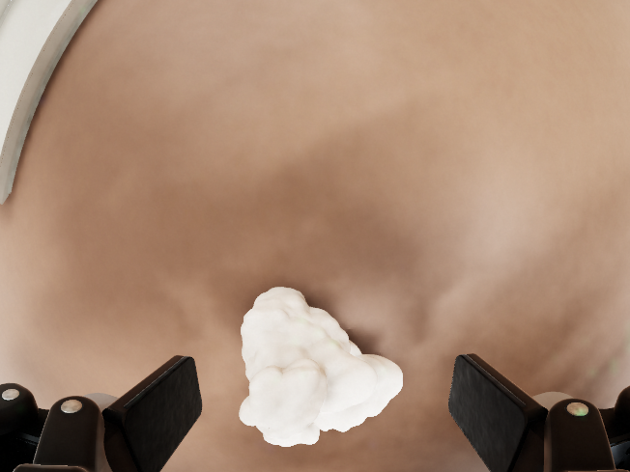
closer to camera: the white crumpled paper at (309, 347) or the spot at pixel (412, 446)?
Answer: the white crumpled paper at (309, 347)
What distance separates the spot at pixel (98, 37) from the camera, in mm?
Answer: approx. 77 mm
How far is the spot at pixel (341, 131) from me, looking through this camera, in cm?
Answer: approx. 8.3 cm
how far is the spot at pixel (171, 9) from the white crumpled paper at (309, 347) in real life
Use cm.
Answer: approx. 13.3 cm
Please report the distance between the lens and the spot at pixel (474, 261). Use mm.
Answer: approx. 88 mm
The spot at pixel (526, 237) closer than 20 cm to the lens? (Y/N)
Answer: Y
